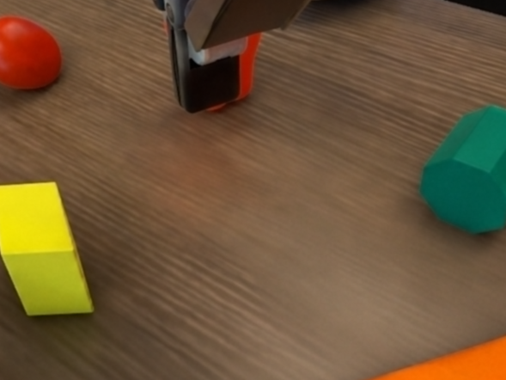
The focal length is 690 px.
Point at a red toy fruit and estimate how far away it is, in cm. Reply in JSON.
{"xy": [25, 47], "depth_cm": 38.5}
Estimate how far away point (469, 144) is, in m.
0.28
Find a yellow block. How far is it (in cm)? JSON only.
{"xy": [45, 266], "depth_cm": 26.5}
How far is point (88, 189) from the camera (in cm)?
33.9
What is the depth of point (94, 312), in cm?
28.5
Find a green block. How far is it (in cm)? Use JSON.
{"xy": [486, 165], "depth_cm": 27.2}
